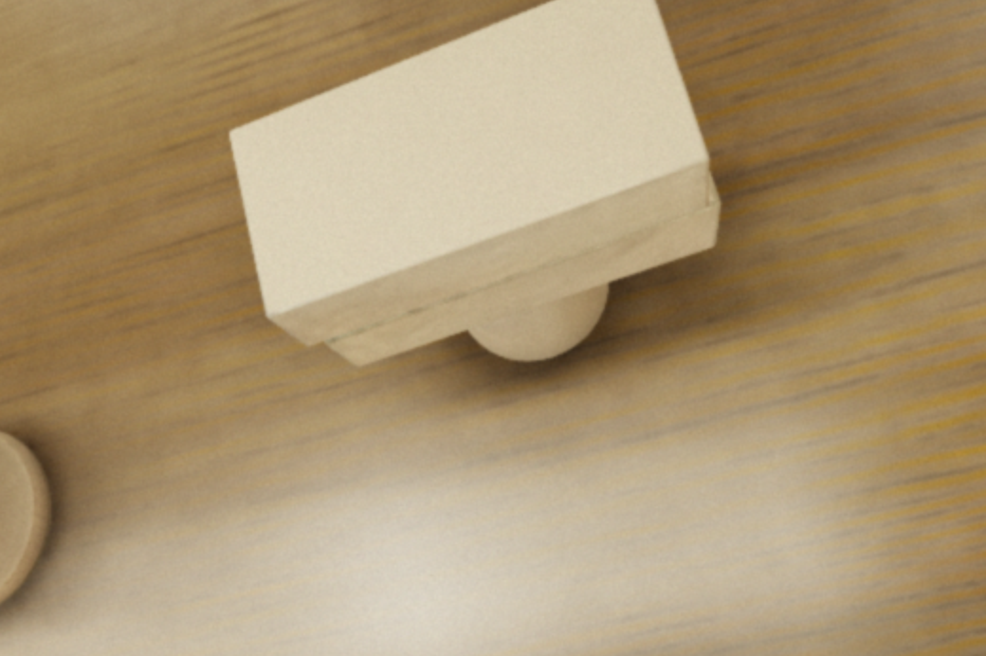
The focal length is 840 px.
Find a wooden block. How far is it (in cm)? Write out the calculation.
Location: (600, 131)
Endpoints: (250, 234), (684, 82)
Span in pixels = sqrt((684 - 250)**2 + (234 - 82)**2) = 460 px
Physical span ~ 6.0 cm
Depth = focal length * physical span / span in pixels = 840 * 6.0 / 460 = 11.0 cm
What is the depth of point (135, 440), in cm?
18.3
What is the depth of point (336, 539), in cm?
16.7
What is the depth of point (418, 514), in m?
0.164
